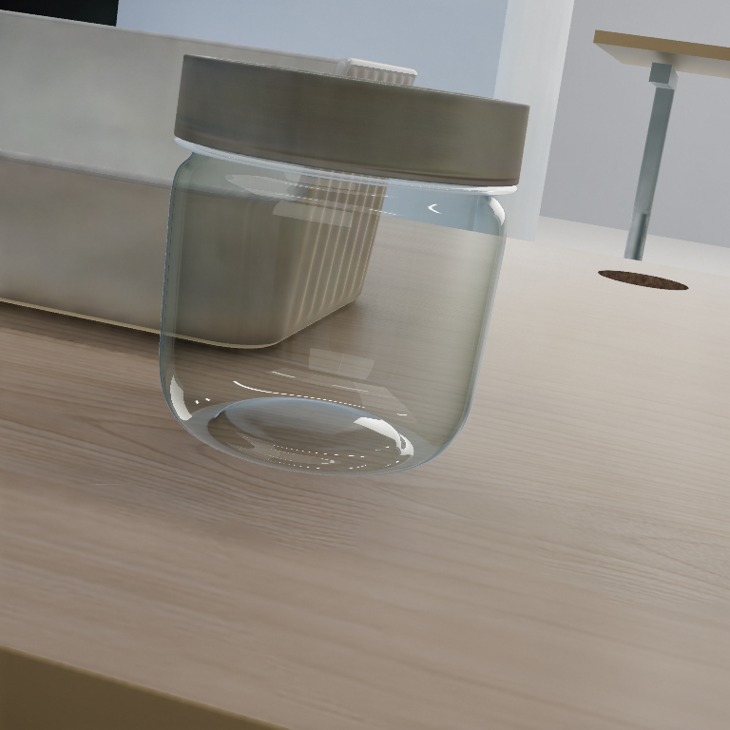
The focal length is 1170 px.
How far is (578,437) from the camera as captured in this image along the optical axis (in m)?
0.321

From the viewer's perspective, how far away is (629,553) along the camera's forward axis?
242 mm

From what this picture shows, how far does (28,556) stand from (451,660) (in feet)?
0.244

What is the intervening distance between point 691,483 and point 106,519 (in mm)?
150

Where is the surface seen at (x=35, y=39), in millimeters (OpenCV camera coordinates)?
(-139, -138, 496)

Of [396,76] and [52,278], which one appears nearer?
[52,278]

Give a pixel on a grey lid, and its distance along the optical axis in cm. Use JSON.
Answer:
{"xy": [246, 111], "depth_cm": 23.6}

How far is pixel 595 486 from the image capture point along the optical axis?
282 mm

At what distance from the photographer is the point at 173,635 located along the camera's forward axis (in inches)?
7.14

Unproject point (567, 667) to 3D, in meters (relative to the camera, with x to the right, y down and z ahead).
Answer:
(0.033, 0.049, 0.190)

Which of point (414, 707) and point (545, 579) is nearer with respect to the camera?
point (414, 707)

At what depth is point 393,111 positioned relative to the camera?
0.757 ft

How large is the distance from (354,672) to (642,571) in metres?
0.080

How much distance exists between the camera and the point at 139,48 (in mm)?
485

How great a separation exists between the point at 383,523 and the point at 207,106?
0.093 m

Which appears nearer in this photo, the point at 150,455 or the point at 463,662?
the point at 463,662

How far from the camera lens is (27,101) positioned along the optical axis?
1.642 feet

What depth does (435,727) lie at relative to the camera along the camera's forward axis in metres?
0.166
